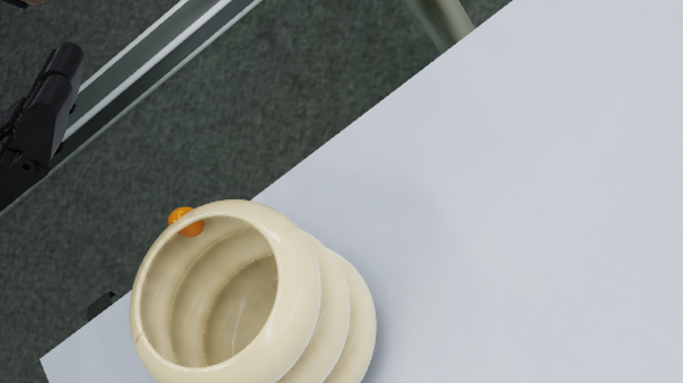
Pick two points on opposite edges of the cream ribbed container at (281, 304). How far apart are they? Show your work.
True size ≈ 12.9 cm
Edge pixels: (143, 261), (366, 372)
Apparent size = √((366 - 143)² + (372 - 261)²) = 249 px
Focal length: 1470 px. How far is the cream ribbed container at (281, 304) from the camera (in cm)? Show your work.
Distance from the camera = focal length · true size / apparent size = 1470 · 12.9 / 249 = 76.2 cm
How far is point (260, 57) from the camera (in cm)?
167.9
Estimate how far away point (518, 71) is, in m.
0.78
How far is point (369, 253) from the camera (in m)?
0.80
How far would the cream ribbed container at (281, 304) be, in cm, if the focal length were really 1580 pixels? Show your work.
Distance from the camera = focal length · true size / apparent size = 1580 · 12.9 / 249 = 81.9 cm
